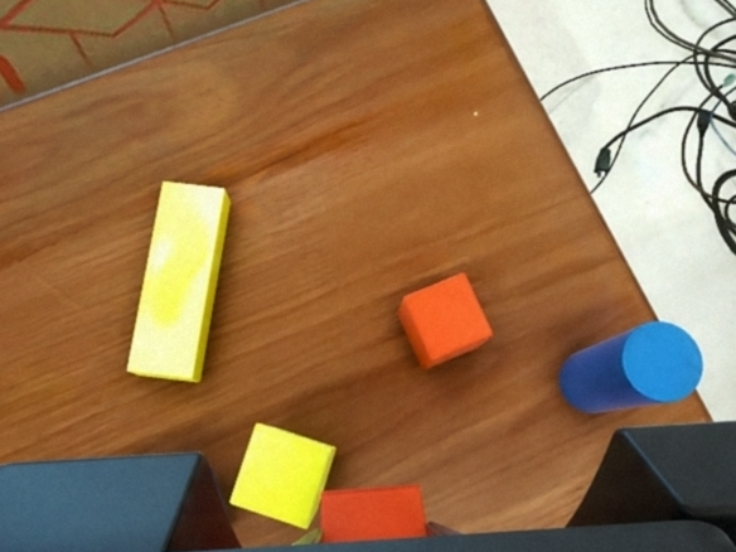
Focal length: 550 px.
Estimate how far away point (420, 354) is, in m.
0.248
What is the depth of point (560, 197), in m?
0.276
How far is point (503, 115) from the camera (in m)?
0.284
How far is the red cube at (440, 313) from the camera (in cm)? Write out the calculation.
True size ≈ 3.3 cm
Endpoints: (428, 286), (459, 355)
Apparent size = √((459 - 428)² + (355 - 286)²) = 76 px
Distance from the camera = focal length · true size / apparent size = 550 · 3.3 / 76 = 23.9 cm
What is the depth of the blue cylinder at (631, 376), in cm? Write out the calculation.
True size ≈ 3.0 cm
Endpoints: (625, 331), (636, 407)
Apparent size = √((636 - 625)² + (407 - 331)²) = 77 px
Distance from the camera = focal length · true size / apparent size = 550 · 3.0 / 77 = 21.4 cm
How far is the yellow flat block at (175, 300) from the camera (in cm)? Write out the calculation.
True size ≈ 9.0 cm
Endpoints: (163, 378), (195, 185)
Apparent size = √((195 - 163)² + (378 - 185)²) = 196 px
Distance from the camera = focal length · true size / apparent size = 550 · 9.0 / 196 = 25.3 cm
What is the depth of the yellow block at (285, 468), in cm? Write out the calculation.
True size ≈ 2.9 cm
Endpoints: (269, 516), (297, 434)
Apparent size = √((297 - 269)² + (516 - 434)²) = 87 px
Distance from the camera = focal length · true size / apparent size = 550 · 2.9 / 87 = 18.3 cm
